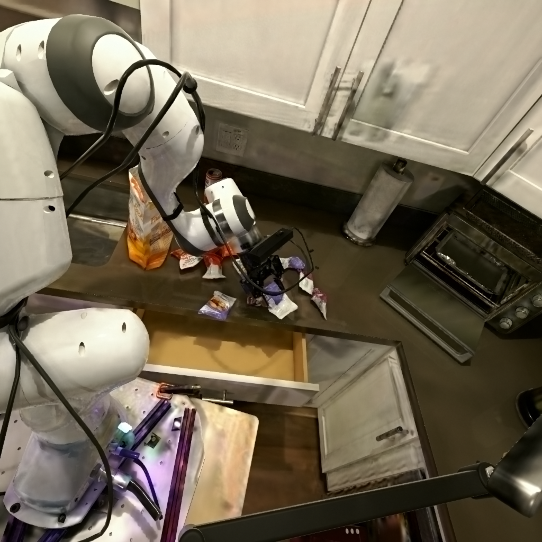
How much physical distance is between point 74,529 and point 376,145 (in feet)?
3.48

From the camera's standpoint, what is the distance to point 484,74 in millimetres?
705

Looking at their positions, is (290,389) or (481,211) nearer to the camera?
(290,389)

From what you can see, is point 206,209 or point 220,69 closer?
point 206,209

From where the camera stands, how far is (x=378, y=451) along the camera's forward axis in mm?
1054

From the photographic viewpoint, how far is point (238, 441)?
720mm

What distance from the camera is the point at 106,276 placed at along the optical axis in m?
0.90

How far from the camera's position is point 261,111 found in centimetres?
77.3

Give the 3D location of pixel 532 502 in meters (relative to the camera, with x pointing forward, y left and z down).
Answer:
(0.234, -0.198, 0.175)

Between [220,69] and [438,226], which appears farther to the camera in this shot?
[438,226]

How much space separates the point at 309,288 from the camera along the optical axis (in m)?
1.04

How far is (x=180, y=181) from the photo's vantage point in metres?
0.54

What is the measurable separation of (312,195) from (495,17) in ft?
2.55

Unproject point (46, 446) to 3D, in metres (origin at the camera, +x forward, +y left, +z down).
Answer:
(0.497, 0.361, 0.283)

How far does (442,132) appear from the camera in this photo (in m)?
0.81

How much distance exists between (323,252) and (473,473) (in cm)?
90.3

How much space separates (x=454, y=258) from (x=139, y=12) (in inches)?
48.76
